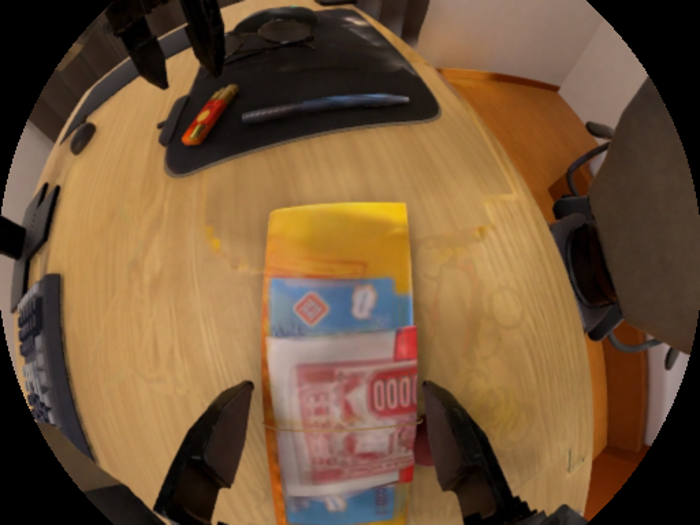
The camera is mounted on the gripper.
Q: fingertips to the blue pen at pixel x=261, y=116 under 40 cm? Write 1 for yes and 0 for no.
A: 1
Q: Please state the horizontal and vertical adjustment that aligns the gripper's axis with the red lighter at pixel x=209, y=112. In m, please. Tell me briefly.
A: Move 0.116 m to the left and 0.162 m up.
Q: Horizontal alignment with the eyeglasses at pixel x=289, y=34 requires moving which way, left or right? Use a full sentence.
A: To center on the eyeglasses at pixel x=289, y=34, the arm must translate left.
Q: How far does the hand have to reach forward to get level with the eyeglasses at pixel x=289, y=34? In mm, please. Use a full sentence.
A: The forward distance from the fingertips along the approach axis to the eyeglasses at pixel x=289, y=34 is 164 mm.
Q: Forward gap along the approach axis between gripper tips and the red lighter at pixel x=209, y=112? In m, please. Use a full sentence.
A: Ignoring sideways offset, the red lighter at pixel x=209, y=112 is ahead of the fingertips along the gripper's pointing direction by 0.115 m.
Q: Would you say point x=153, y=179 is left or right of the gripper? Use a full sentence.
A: In the photo, point x=153, y=179 is found to the left of the gripper.
